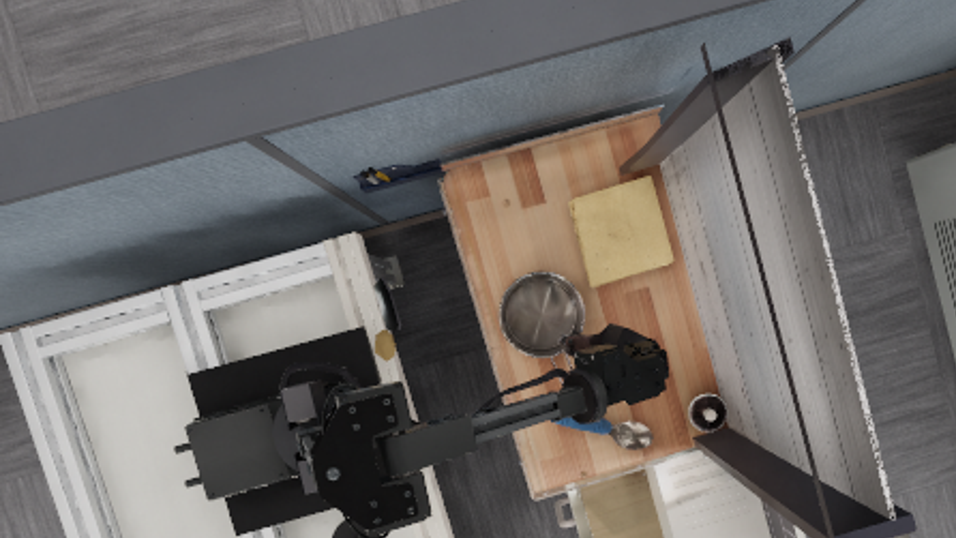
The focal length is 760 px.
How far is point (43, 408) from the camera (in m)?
0.907
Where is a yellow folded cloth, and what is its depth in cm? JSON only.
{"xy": [626, 226], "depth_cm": 90.0}
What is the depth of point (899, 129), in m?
1.454
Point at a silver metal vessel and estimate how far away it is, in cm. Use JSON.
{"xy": [547, 299], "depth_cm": 90.8}
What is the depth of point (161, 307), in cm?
90.7
